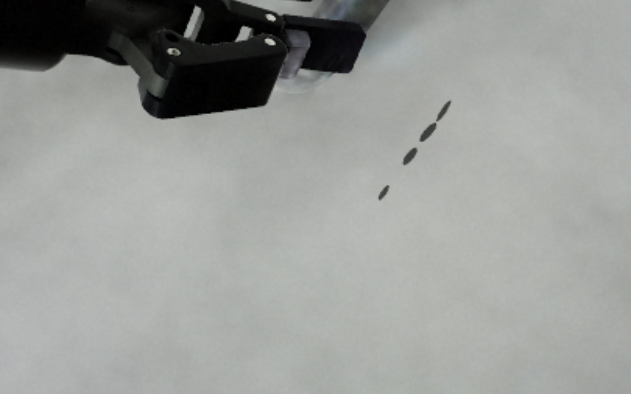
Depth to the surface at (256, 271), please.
4.8ft

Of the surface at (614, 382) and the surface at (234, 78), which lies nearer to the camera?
The surface at (234, 78)

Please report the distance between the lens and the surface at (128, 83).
4.6ft

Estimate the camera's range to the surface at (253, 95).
4.1ft

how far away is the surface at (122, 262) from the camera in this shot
4.8ft

